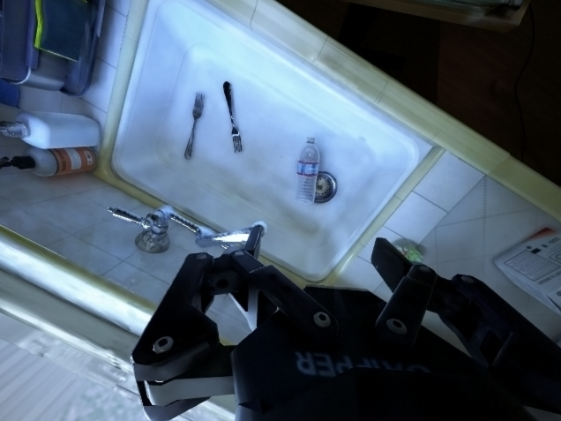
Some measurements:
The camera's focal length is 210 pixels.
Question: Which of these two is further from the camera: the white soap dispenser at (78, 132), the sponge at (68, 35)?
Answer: the white soap dispenser

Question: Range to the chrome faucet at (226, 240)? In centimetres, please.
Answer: 38.8 centimetres

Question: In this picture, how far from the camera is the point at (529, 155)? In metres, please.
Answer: 1.250 metres

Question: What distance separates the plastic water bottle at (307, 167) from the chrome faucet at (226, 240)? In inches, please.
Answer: 13.8 inches

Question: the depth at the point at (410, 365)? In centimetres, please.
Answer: 6.4 centimetres

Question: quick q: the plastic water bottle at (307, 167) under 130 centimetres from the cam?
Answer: yes

